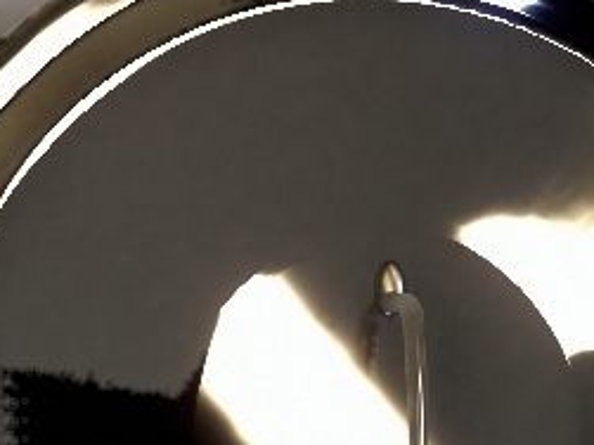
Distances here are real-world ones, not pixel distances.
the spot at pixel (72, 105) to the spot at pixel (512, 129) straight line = 4.1cm
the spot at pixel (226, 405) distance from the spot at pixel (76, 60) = 3.4cm
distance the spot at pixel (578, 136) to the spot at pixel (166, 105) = 3.9cm
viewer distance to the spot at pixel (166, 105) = 13.8cm
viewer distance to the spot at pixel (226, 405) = 13.3cm
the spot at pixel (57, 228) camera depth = 13.5cm
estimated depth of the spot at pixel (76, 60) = 13.6cm
